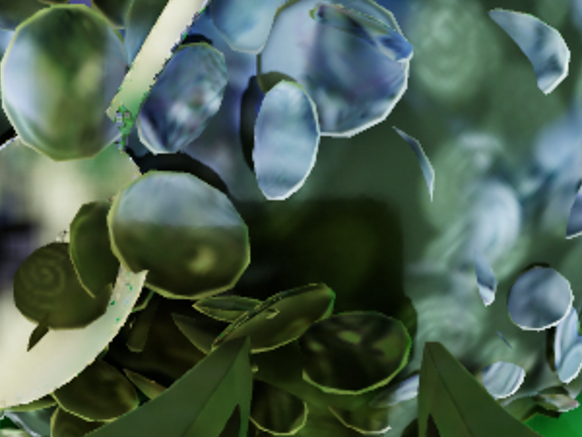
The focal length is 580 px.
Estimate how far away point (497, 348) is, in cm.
12.9
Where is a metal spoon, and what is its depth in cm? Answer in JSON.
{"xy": [35, 189], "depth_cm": 9.9}
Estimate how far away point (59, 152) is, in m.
0.090
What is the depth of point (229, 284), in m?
0.102
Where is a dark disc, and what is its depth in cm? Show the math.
Location: (328, 348)
Opposite edges: (306, 360), (411, 345)
Apparent size = sqrt((411 - 306)^2 + (360 - 345)^2) = 106 px
Real size ≈ 2.2 cm
Distance from the camera = focal length * real size / apparent size = 580 * 2.2 / 106 = 12.0 cm
